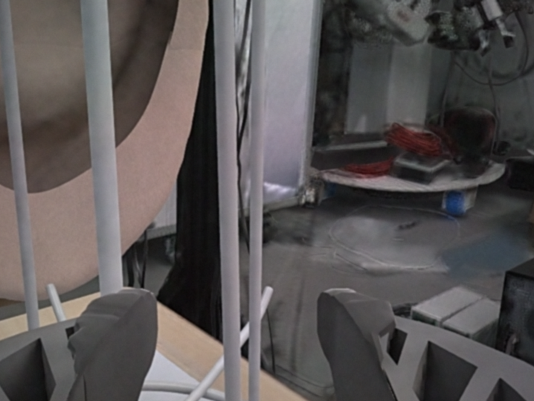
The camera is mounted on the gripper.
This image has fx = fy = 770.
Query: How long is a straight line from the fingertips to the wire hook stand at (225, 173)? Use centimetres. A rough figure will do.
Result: 3 centimetres.
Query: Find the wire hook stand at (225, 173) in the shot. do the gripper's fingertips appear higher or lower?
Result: Lower.
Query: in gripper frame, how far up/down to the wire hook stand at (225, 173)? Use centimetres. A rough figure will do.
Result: 2 centimetres up.
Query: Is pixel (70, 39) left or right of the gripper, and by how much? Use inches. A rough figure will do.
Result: 3 inches left.
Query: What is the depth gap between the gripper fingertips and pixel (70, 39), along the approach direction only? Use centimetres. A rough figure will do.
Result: 27 centimetres.
